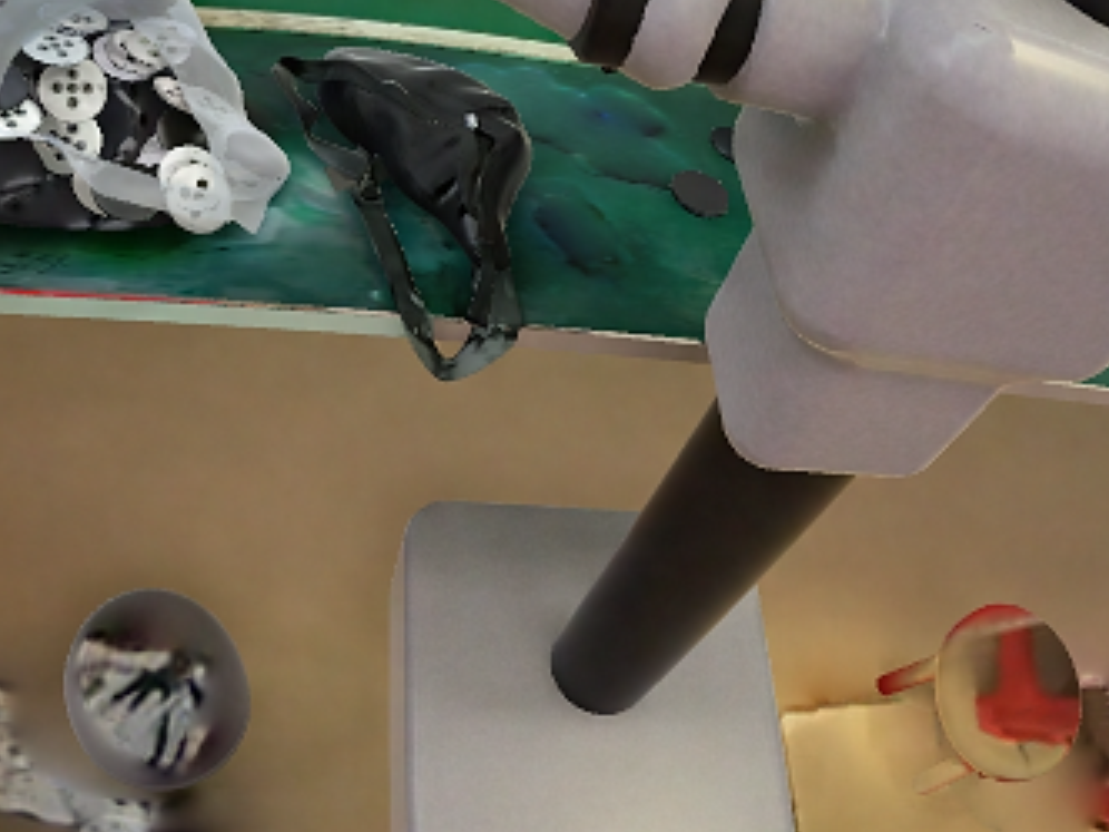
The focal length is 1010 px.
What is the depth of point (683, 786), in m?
1.139
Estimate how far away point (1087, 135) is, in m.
0.397
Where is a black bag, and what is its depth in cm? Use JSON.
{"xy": [435, 118], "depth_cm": 88.3}
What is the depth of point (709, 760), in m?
1.164
